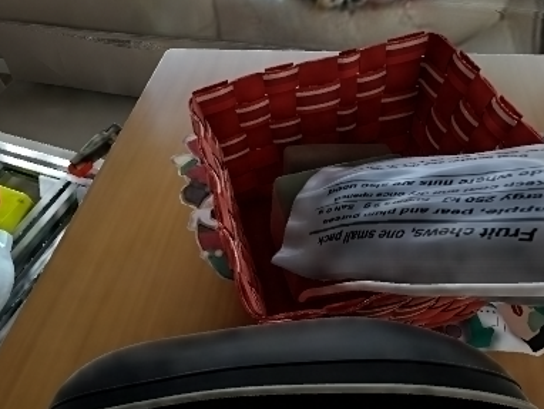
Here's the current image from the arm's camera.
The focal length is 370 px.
The surface at <221, 260> is how far from the camera, in metres? Just the number.
Answer: 0.224
The surface at <490, 187> is how far from the camera, in metres? Just the number.
Answer: 0.131
The surface at <353, 69> is how far from the camera, in metres? Just the number.
Answer: 0.207
The surface at <501, 395> is how far from the camera, in metres? Just the number.
Answer: 0.089
